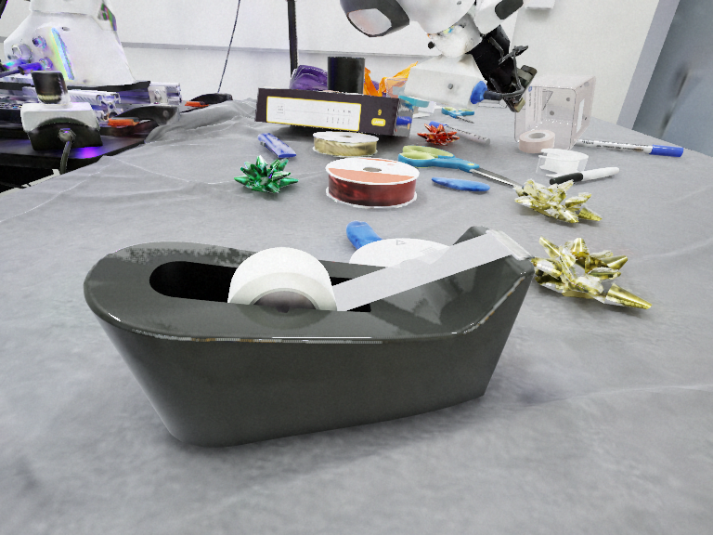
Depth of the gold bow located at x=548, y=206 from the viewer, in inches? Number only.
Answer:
14.3
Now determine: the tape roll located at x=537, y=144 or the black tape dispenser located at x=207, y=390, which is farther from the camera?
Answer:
tape roll
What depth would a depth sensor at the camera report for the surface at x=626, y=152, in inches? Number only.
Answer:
26.5
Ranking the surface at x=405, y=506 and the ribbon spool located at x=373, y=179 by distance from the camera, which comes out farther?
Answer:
ribbon spool located at x=373, y=179
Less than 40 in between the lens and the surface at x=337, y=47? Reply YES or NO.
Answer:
NO.
